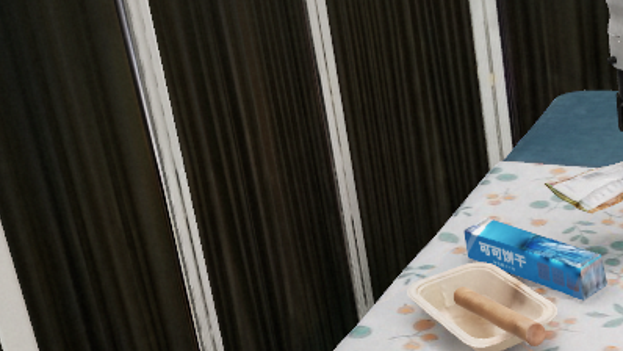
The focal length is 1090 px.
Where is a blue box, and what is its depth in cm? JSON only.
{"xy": [586, 265], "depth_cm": 138.6}
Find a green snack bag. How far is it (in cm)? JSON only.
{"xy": [589, 195], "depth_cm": 147.0}
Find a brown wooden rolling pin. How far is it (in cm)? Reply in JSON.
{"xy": [476, 306], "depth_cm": 134.1}
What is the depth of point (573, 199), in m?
1.473
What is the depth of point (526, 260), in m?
1.448
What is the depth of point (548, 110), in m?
2.034
